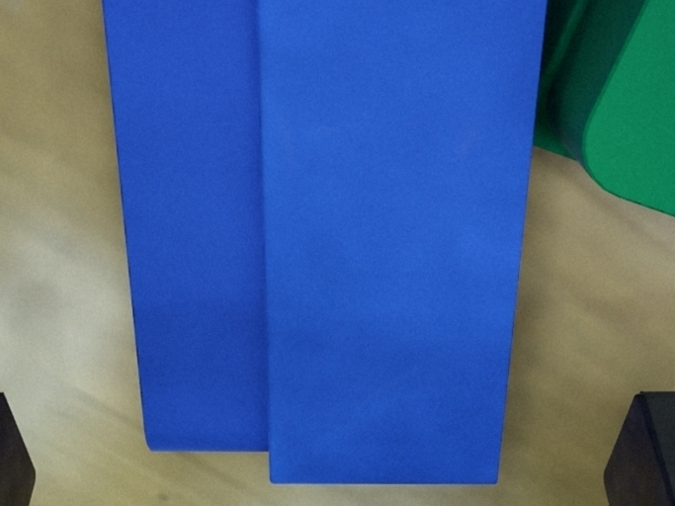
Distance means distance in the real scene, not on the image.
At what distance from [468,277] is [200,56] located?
50 millimetres

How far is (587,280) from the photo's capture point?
16.6 centimetres

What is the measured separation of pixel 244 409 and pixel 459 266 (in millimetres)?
42

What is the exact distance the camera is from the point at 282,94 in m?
0.118

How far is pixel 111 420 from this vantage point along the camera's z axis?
177 millimetres

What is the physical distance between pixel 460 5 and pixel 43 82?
2.94 inches

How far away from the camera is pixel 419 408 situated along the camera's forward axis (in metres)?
0.139

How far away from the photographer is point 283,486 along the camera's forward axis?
7.26 inches

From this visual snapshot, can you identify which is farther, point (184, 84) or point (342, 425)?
point (342, 425)

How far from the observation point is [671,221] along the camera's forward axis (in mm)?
161

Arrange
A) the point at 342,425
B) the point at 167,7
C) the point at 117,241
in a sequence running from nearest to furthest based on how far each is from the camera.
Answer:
the point at 167,7, the point at 342,425, the point at 117,241

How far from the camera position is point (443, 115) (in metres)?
0.120

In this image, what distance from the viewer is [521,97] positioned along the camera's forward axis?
0.119m

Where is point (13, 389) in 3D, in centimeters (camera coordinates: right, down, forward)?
(-6.5, 2.7, 17.4)

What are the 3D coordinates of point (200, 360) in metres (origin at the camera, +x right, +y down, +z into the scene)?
(-0.022, 0.017, 0.137)

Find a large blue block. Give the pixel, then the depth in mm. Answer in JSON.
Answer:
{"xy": [263, 293], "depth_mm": 132}

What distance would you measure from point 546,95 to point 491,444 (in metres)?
0.056

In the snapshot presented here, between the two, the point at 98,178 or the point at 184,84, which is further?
the point at 98,178
